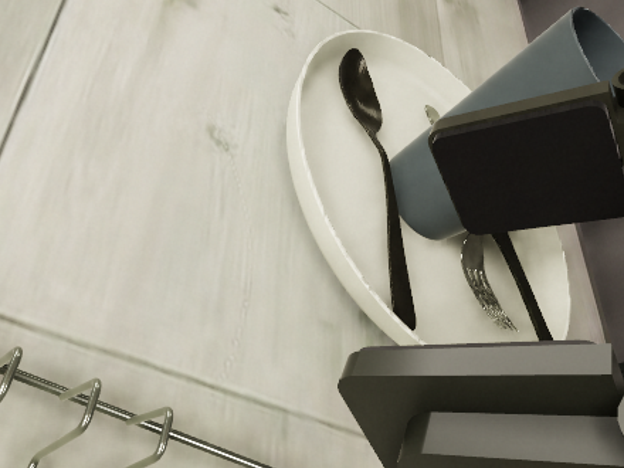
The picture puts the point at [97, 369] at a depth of 10.1 inches.
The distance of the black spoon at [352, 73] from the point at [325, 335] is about 7.7 inches.
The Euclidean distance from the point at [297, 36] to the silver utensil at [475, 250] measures 7.5 inches.
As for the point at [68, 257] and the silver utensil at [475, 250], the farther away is the silver utensil at [475, 250].
